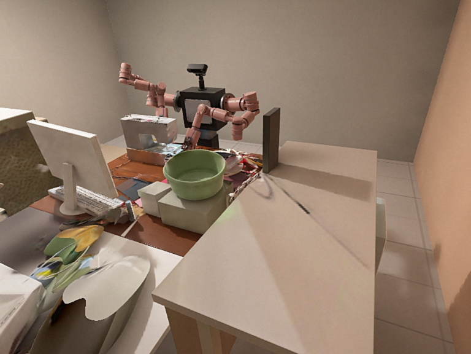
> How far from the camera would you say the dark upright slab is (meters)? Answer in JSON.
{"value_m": 1.21}
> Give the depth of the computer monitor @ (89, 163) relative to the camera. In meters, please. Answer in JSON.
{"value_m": 1.25}
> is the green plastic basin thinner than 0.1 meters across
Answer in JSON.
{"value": false}
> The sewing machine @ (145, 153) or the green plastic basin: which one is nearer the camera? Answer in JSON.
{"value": "green plastic basin"}
